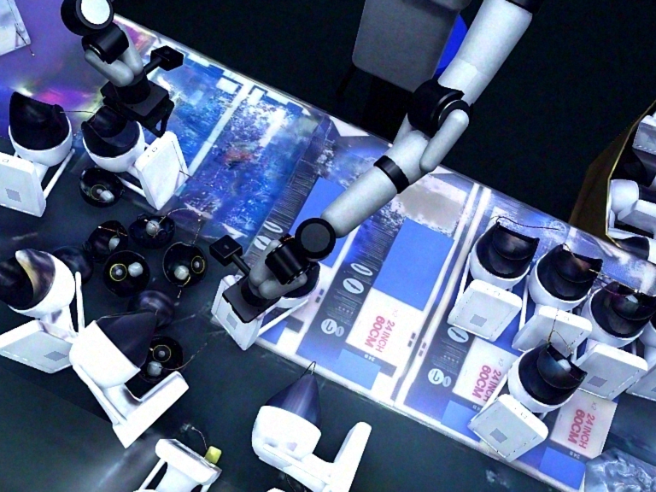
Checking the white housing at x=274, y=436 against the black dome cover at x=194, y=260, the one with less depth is the white housing.
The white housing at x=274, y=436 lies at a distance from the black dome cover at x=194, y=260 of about 0.40 metres.
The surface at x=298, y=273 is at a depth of 1.19 metres.
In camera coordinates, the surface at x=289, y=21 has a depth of 2.69 metres.
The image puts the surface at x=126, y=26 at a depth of 1.69 metres.
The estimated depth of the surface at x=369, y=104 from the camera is 1.84 metres.
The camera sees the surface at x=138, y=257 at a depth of 1.43 metres.
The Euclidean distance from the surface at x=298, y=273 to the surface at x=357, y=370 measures 0.33 metres.
